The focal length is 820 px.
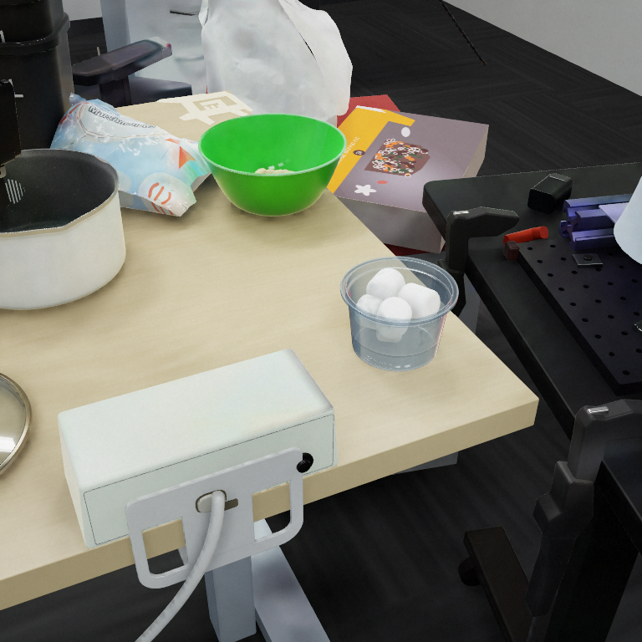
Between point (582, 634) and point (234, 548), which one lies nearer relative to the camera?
point (234, 548)

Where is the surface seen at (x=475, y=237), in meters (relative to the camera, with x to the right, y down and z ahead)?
(0.167, -0.090, 0.892)

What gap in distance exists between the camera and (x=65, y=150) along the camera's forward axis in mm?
821

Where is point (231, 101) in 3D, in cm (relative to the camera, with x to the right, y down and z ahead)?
(-12.6, -30.7, 115.4)

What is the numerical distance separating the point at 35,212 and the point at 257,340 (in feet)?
1.01

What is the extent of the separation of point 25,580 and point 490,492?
120.5 centimetres

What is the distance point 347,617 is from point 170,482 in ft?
3.10

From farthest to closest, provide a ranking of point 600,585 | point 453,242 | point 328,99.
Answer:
point 328,99, point 600,585, point 453,242

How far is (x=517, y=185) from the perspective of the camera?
99.3cm

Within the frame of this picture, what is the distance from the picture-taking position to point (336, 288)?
776 mm

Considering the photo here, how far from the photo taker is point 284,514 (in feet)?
5.09

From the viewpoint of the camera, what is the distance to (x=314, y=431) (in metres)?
0.56

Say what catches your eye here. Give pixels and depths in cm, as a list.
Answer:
- thick white cord [184, 590]: 57.7 cm
- white box [127, 469]: 51.0 cm
- green bowl [260, 134]: 94.5 cm

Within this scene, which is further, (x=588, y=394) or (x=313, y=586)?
(x=313, y=586)

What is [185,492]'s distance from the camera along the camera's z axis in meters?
0.53

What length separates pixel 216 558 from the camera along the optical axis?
0.58m

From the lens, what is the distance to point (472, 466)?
1.66m

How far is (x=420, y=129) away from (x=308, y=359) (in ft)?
2.71
